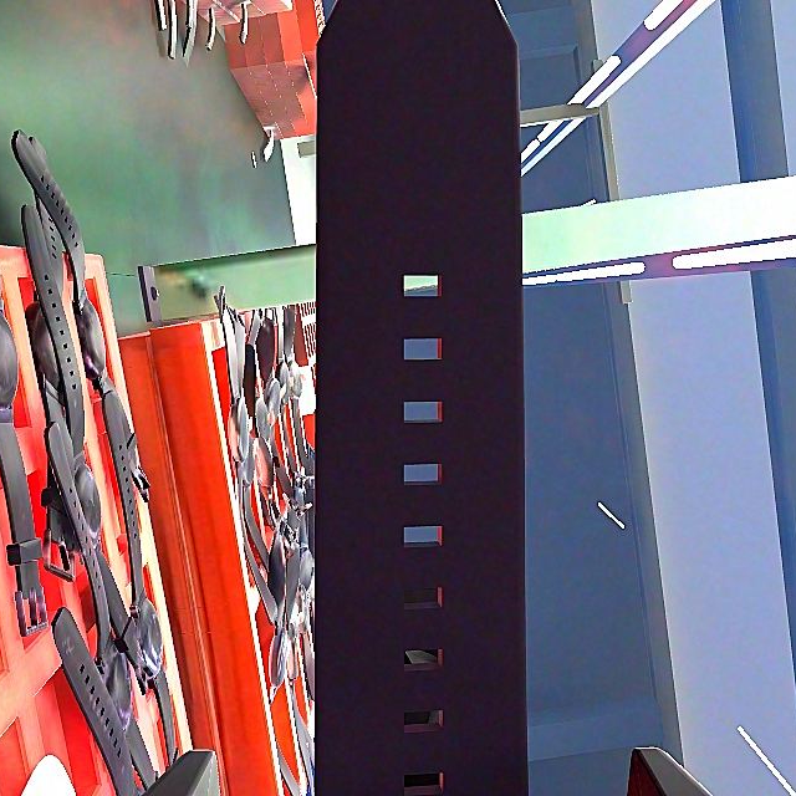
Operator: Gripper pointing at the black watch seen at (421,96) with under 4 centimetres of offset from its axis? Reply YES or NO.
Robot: NO
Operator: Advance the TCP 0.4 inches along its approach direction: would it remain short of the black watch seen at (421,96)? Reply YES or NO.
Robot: YES
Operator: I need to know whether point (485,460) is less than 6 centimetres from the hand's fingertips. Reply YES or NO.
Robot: YES
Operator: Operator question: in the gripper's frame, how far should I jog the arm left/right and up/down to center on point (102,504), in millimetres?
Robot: 159 millimetres to the left and 178 millimetres down
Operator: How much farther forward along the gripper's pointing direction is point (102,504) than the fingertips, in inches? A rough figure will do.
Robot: 15 inches
